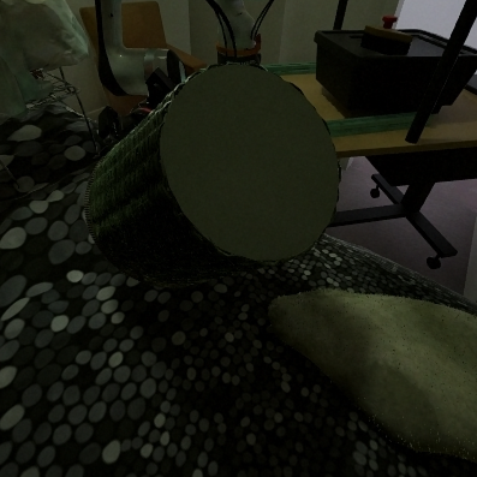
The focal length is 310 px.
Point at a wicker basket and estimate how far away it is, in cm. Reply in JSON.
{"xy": [232, 147], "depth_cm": 27.0}
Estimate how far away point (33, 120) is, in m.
0.944
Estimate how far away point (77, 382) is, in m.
0.408
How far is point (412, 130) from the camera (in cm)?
86.4
